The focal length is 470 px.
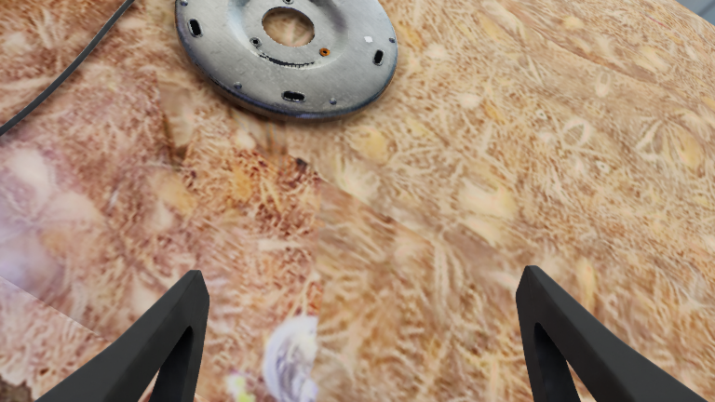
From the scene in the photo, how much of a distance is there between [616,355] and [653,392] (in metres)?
0.01

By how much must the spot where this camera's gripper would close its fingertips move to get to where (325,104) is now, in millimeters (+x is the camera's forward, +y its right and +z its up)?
(184, -23, 88)

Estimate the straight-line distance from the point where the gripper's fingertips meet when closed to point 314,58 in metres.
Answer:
0.24

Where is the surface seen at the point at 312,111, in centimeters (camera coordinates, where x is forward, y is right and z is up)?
(31.2, -3.0, 5.9)

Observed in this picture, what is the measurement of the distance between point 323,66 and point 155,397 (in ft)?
0.85

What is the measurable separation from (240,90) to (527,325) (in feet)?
0.78

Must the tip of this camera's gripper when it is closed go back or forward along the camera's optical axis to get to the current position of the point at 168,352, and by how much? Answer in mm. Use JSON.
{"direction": "back", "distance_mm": 23}

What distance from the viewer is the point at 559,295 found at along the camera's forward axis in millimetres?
112

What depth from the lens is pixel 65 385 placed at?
8.7 centimetres

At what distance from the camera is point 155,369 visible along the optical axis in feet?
0.34

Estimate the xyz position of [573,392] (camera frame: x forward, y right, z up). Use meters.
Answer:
(0.115, 0.053, -0.047)

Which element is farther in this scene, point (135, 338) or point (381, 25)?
point (381, 25)

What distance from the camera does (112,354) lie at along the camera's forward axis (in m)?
0.10

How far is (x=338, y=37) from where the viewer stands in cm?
35.2

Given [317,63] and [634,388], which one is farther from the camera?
[317,63]

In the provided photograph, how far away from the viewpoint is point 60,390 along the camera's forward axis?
8.6 centimetres

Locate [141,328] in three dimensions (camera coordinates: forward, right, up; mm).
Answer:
(104, -48, -28)

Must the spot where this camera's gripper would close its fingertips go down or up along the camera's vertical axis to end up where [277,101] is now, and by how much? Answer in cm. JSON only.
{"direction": "up", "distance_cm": 8.7}

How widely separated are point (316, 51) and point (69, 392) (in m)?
0.29

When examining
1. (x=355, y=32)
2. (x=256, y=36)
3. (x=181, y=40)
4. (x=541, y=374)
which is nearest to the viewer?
(x=541, y=374)

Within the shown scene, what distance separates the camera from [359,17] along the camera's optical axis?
0.36m

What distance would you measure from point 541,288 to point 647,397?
0.04 metres

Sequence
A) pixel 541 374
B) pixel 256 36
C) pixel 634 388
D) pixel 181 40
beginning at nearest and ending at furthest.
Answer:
pixel 634 388
pixel 541 374
pixel 181 40
pixel 256 36

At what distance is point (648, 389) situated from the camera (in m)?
0.08

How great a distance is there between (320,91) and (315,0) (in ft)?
0.30

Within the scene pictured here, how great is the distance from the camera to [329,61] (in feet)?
1.10

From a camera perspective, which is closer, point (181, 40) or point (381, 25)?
point (181, 40)
